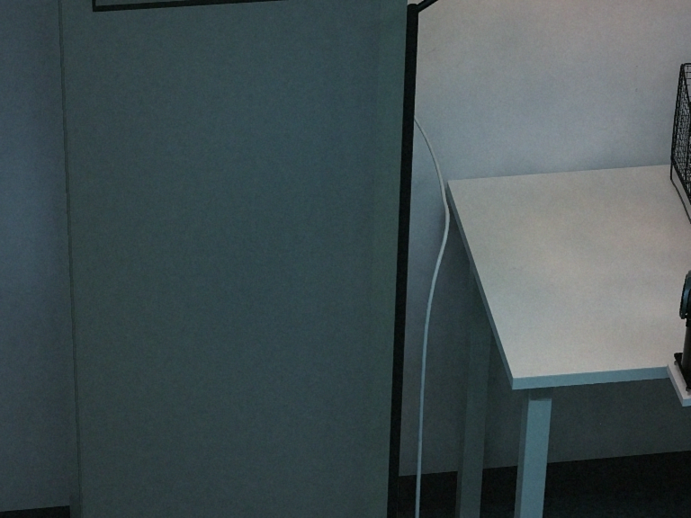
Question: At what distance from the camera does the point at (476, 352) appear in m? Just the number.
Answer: 4.97

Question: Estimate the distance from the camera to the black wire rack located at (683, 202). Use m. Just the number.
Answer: 4.78

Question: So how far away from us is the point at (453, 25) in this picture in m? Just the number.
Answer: 4.66

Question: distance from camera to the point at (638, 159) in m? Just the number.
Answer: 4.88

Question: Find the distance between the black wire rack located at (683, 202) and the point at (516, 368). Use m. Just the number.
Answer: 0.59

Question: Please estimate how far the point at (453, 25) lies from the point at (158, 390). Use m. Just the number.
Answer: 0.82

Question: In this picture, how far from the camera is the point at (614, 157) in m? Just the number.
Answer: 4.87

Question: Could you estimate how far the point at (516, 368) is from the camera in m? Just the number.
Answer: 4.38

